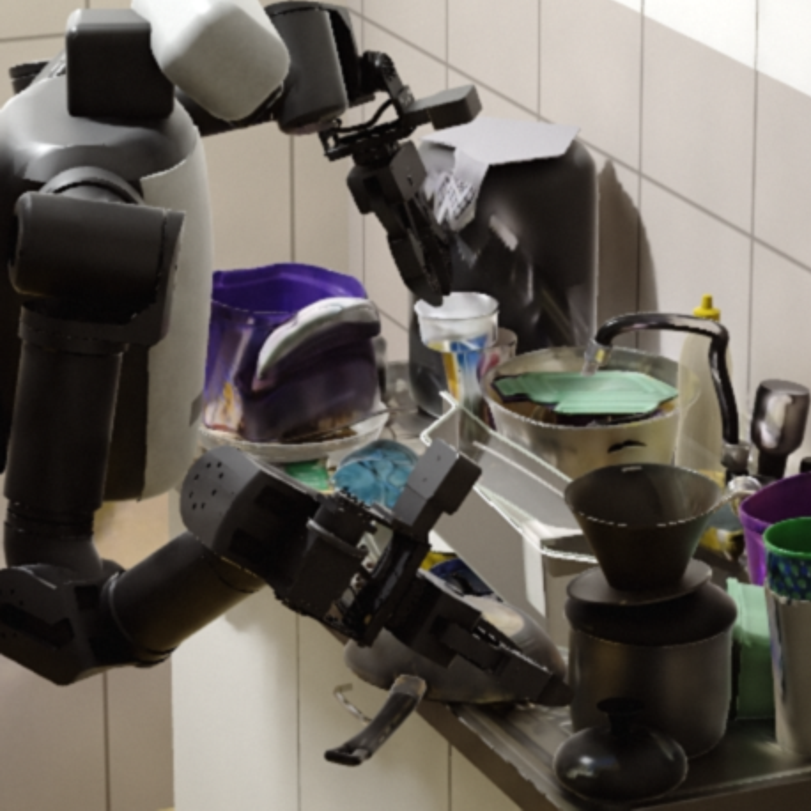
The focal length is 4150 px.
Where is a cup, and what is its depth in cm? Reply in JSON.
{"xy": [459, 316], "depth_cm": 452.3}
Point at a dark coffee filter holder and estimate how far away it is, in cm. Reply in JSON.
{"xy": [625, 535], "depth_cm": 363.4}
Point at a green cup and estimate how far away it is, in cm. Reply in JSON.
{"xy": [799, 563], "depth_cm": 365.8}
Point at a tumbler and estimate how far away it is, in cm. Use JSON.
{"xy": [808, 680], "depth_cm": 369.5}
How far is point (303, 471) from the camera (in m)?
4.380
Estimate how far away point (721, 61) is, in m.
4.357
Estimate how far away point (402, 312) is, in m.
5.271
